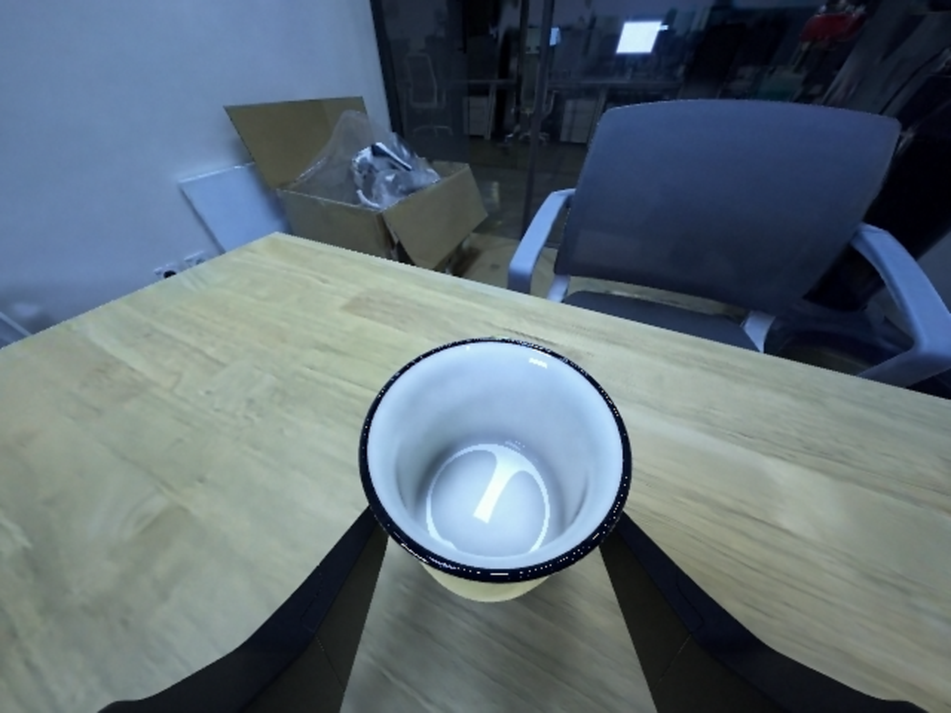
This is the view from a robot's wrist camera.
Looking at the yellow mug, how wide is it?
A) 4 centimeters
B) 2 centimeters
C) 1 centimeter
D) 9 centimeters
D
Which is closer: the grey office chair at x=706, y=168, the yellow mug?
A) the yellow mug
B) the grey office chair
A
